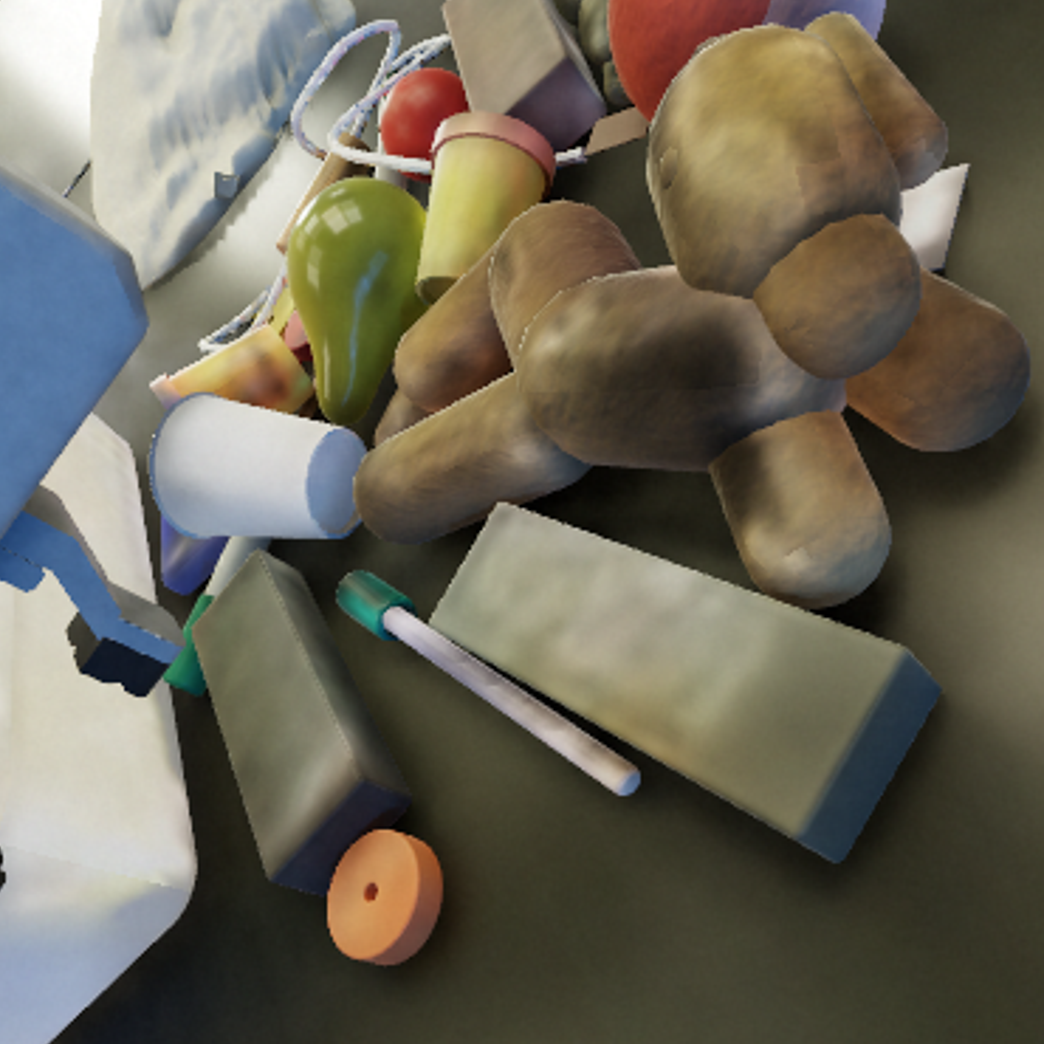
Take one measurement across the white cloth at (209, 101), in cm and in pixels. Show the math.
True span ≈ 13.3 cm
Endpoints: (99, 27), (276, 146)
Apparent span = sqrt((276 - 99)^2 + (146 - 27)^2) = 213 px
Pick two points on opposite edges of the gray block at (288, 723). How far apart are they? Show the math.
True span ≈ 4.9 cm
Endpoints: (229, 753), (357, 689)
Apparent span = sqrt((357 - 229)^2 + (753 - 689)^2) = 143 px
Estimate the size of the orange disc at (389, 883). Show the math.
True span ≈ 3.5 cm
Endpoints: (364, 961), (406, 835)
Apparent span = sqrt((406 - 364)^2 + (961 - 835)^2) = 133 px
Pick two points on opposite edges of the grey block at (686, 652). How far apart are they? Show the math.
True span ≈ 4.2 cm
Endpoints: (632, 747), (727, 584)
Apparent span = sqrt((727 - 632)^2 + (747 - 584)^2) = 189 px
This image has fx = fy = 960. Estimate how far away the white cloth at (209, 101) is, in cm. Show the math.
Distance from the camera = focal length * true span / apparent span = 960 * 13.3 / 213 = 59.9 cm
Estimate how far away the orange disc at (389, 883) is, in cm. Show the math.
Distance from the camera = focal length * true span / apparent span = 960 * 3.5 / 133 = 25.3 cm
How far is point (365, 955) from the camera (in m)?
0.26
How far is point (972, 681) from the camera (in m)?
0.19
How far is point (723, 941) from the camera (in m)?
0.21
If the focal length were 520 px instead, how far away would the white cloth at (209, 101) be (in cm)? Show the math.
Distance from the camera = focal length * true span / apparent span = 520 * 13.3 / 213 = 32.5 cm
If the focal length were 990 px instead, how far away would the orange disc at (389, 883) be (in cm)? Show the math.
Distance from the camera = focal length * true span / apparent span = 990 * 3.5 / 133 = 26.1 cm
